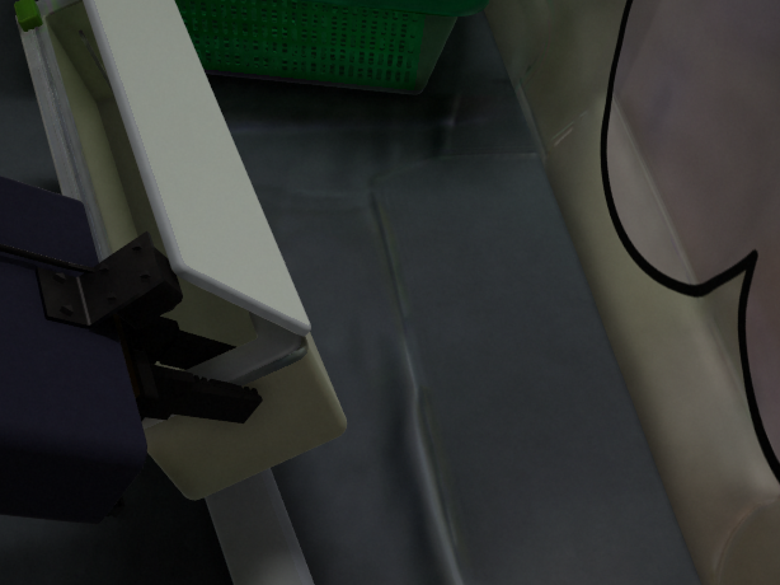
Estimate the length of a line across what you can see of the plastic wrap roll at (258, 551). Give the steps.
Actual size ≈ 3.9 cm
Opposite edges: (226, 564), (296, 538)
Apparent size = √((296 − 226)² + (564 − 538)²) = 75 px
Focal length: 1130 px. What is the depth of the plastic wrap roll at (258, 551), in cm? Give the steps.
Depth = focal length × actual size / apparent size = 1130 × 3.9 / 75 = 58.8 cm
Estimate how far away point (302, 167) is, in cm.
83.4
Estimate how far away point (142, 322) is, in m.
0.444
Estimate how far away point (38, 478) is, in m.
0.394
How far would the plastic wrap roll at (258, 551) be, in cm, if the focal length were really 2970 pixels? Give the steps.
Depth = focal length × actual size / apparent size = 2970 × 3.9 / 75 = 154.4 cm
